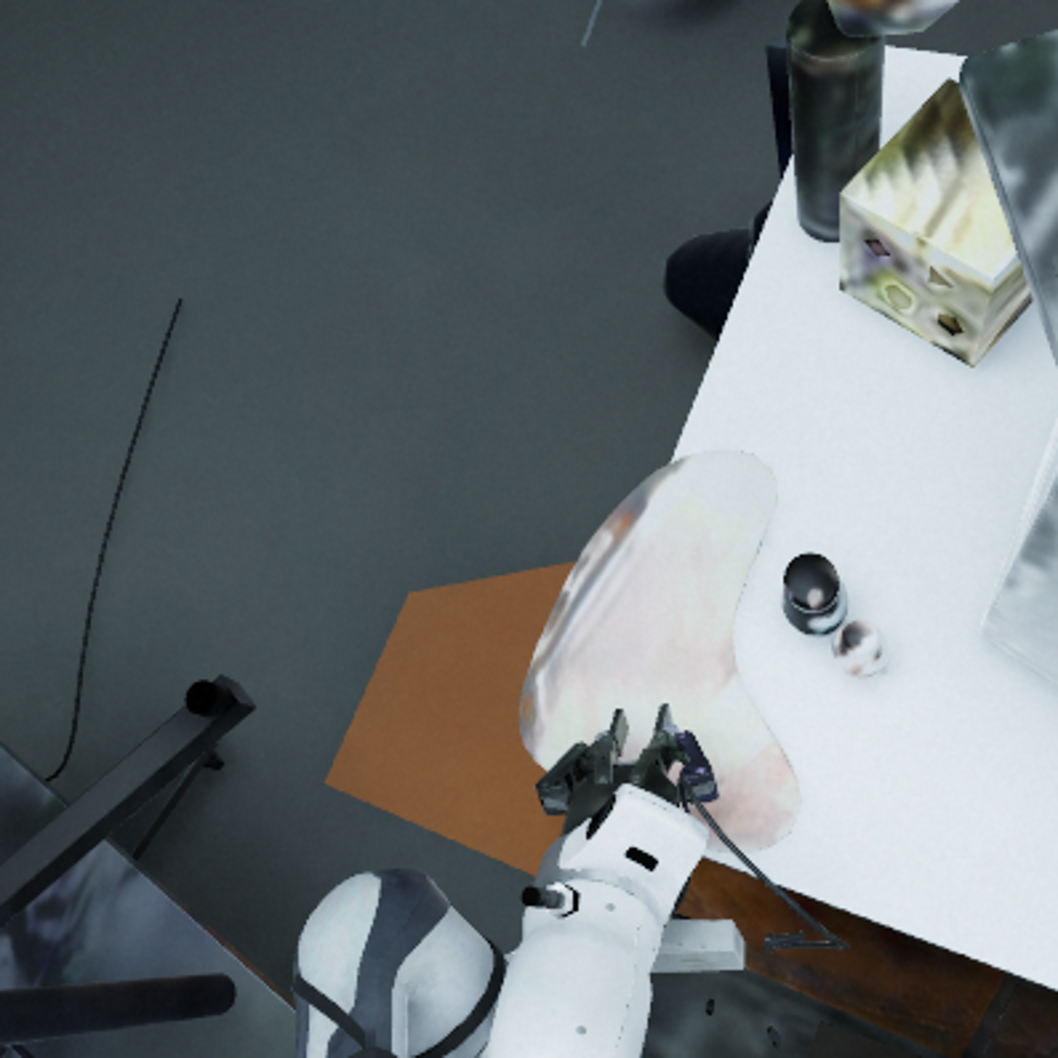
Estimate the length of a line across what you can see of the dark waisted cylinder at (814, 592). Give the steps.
Physical span ≈ 7.3 cm
Edges: (814, 552), (814, 636)
Span in pixels = 636 - 552 = 84 px
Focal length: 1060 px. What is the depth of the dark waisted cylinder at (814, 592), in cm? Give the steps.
Distance = focal length · physical span / span in pixels = 1060 · 7.3 / 84 = 92.1 cm
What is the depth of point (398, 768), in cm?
165.1
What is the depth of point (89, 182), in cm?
215.9
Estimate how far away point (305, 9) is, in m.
2.162
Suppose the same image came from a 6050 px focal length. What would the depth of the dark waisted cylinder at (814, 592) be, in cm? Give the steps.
Distance = focal length · physical span / span in pixels = 6050 · 7.3 / 84 = 525.8 cm
